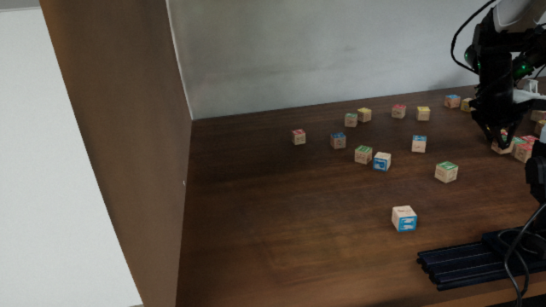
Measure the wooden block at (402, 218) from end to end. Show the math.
Actual size ≈ 4.3 cm
Endpoints: (391, 219), (417, 217)
Size in the image = √((417 − 391)² + (219 − 217)²) = 26 px
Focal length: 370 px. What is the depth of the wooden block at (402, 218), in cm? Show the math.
Distance = focal length × actual size / size in the image = 370 × 4.3 / 26 = 61.2 cm
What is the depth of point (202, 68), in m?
1.102
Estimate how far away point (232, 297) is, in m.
0.519
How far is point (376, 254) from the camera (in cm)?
57.5
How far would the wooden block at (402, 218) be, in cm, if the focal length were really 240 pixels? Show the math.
Distance = focal length × actual size / size in the image = 240 × 4.3 / 26 = 39.7 cm
